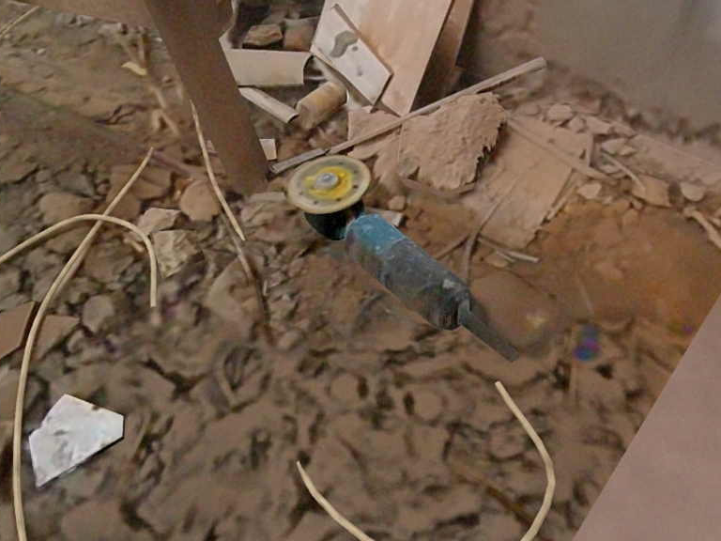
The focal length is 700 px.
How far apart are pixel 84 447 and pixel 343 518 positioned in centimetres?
26.3

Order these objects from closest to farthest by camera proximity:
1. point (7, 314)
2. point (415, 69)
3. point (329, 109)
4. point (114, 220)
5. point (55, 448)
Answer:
1. point (55, 448)
2. point (7, 314)
3. point (114, 220)
4. point (415, 69)
5. point (329, 109)

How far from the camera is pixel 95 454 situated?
65.9 cm

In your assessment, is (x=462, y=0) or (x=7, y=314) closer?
(x=7, y=314)

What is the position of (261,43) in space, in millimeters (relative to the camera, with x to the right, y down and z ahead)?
(-151, -347, 1060)

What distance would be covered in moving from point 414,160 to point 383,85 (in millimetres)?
165

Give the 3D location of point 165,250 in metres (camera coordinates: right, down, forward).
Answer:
(-0.220, -0.023, 0.777)

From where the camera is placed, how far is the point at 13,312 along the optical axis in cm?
76.4

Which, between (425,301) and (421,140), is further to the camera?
(421,140)

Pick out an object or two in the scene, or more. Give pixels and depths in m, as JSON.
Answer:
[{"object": "cream cord", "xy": [101, 218], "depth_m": 0.847}, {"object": "angle grinder", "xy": [426, 280], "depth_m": 0.705}]

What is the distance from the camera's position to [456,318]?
698 mm

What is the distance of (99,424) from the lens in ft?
2.224

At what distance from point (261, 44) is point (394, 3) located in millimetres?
239

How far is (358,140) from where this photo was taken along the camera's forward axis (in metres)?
0.920

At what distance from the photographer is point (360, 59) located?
3.164 feet

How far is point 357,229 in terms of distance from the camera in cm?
75.8

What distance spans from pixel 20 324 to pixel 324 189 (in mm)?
366

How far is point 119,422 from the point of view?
2.224 ft
